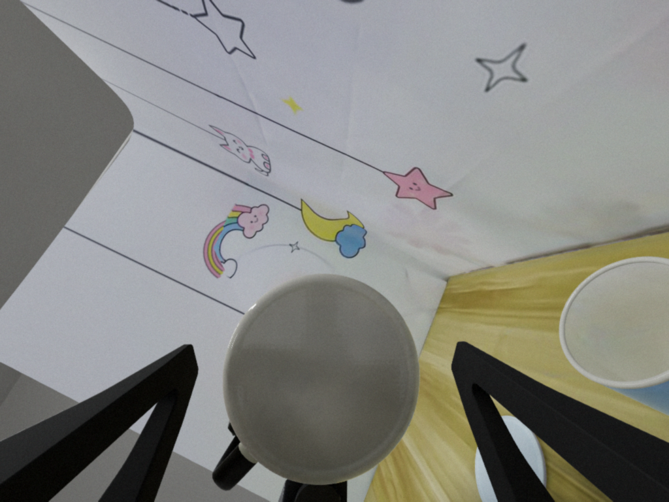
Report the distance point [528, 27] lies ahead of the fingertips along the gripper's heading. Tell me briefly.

About 13.0cm, forward only.

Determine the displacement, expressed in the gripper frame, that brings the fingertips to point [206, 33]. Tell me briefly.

That's 12.9cm left, 17.6cm up and 30.7cm forward.

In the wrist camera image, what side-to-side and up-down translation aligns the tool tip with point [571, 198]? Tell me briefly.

Move the gripper 24.6cm right and 1.5cm up.

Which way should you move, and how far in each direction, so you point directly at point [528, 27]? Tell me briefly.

Needs 12.9cm right and 13.7cm up to point at point [528, 27].

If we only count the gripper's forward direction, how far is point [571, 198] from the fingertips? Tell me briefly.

Approximately 18.5cm.

